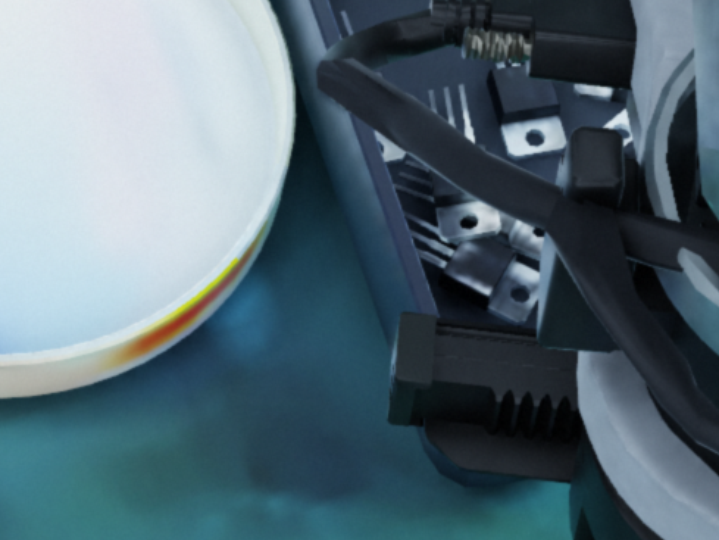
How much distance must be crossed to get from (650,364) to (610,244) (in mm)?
18

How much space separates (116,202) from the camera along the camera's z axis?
2.358 feet

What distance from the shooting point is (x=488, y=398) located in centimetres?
58.9

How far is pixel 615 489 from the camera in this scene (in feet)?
1.847

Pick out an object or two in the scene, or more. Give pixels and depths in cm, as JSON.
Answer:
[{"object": "white bowl", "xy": [40, 197], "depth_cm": 71.8}]

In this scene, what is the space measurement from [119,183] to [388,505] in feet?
0.233

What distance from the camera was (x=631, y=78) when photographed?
603 mm

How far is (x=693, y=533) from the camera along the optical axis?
0.546m

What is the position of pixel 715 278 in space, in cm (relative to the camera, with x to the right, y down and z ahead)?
(4.2, 0.1, 51.9)

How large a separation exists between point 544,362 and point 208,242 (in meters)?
0.137

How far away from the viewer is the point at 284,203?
2.375 feet

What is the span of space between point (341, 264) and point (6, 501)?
2.74 inches

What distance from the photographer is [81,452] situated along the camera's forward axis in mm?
699

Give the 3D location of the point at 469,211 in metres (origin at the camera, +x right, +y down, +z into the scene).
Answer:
(0.018, -0.010, 0.717)

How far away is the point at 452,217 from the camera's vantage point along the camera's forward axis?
0.717m
